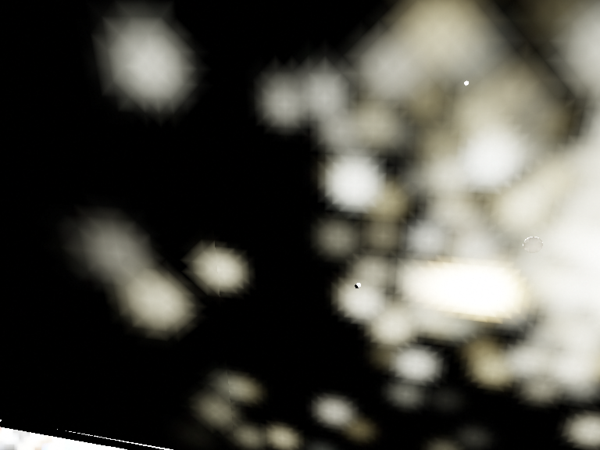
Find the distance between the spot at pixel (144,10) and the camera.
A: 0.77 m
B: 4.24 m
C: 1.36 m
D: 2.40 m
C
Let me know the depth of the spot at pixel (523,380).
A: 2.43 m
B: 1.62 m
B
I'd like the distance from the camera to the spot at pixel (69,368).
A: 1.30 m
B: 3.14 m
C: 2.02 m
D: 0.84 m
C
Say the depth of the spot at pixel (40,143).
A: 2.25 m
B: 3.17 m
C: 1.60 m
C
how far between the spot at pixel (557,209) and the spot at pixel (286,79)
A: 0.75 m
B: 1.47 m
A
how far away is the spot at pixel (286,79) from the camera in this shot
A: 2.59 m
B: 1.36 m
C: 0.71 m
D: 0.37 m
B
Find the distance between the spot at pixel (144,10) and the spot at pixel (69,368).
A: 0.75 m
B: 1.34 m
B
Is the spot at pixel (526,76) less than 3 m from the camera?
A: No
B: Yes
B
